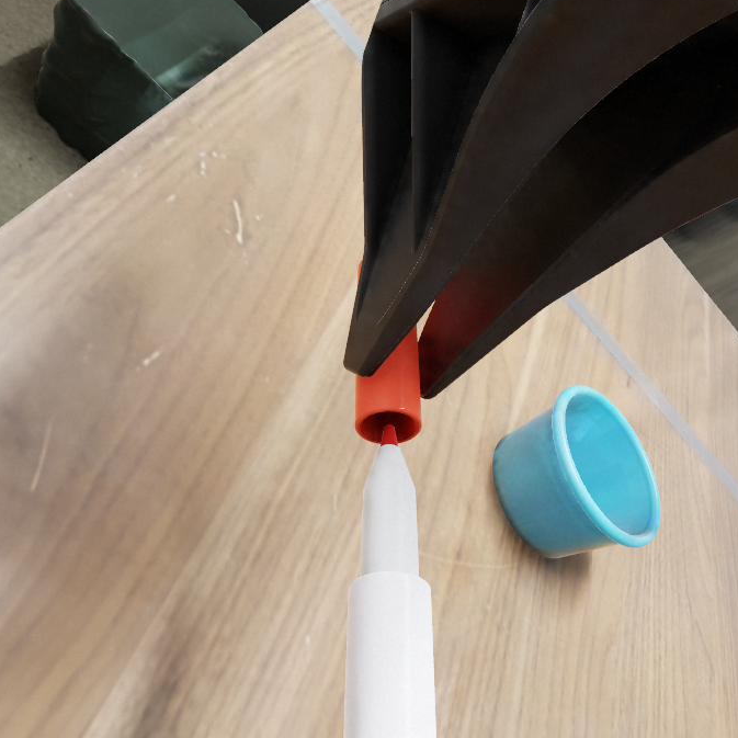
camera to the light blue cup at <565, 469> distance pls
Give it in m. 0.354 meters
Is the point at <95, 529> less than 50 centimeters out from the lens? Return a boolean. True
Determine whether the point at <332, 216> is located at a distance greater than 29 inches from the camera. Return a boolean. False
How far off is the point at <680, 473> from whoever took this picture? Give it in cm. 53.5 centimeters
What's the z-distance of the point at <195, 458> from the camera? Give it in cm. 27.8 centimeters
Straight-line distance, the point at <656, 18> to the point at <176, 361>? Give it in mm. 207 millimeters
